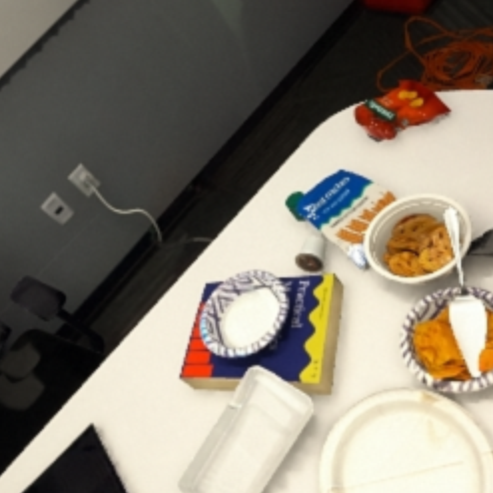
Q1. Estimate the patterned paper bowl at (266,306)'s real width, not how big it looks in the image. (in centimeters)
A1. 15.1

Q2. Which one is farther, camera-wise: the white plate at (424,470) or the patterned paper bowl at (266,306)?
A2. patterned paper bowl

Q3. I'd like the distance from the camera to the translucent plastic tray at (220,462). (in centimeters)
A3. 86.3

